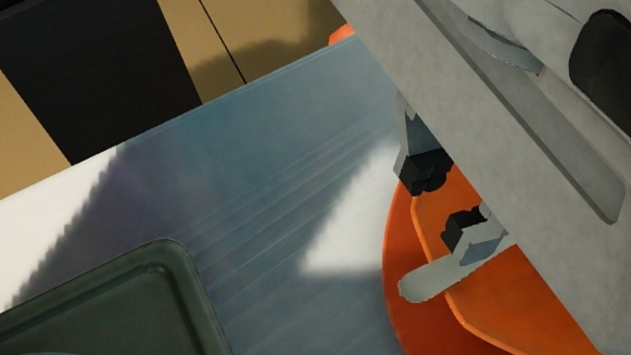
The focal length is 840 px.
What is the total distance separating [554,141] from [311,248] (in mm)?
256

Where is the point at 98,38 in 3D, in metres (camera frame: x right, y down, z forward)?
(-0.182, -0.117, 0.699)

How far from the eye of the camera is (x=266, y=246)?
50.2 centimetres

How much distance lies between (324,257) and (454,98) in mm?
218

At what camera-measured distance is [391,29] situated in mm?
318

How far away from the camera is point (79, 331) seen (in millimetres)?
491

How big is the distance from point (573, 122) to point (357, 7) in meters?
0.128

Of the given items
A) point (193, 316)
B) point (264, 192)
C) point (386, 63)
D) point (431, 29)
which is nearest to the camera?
point (431, 29)

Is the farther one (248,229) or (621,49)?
(248,229)

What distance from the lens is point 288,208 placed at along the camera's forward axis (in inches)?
20.22

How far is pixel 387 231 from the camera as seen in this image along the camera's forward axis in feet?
1.512

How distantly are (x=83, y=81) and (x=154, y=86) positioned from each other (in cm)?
7.0

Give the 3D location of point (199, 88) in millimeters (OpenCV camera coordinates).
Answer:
(-235, -180, 1693)

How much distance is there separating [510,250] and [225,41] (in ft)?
4.492

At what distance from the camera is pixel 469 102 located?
286 mm

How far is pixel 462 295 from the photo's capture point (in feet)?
1.273

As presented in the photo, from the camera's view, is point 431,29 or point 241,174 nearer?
point 431,29

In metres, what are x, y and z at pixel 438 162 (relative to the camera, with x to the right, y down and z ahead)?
(0.050, -0.006, 0.347)

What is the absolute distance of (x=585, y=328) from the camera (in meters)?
0.262

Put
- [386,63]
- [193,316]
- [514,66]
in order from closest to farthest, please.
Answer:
[514,66], [386,63], [193,316]

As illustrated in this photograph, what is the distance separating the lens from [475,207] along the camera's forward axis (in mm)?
334

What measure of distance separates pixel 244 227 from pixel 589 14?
0.329m

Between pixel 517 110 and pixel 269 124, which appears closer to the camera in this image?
pixel 517 110
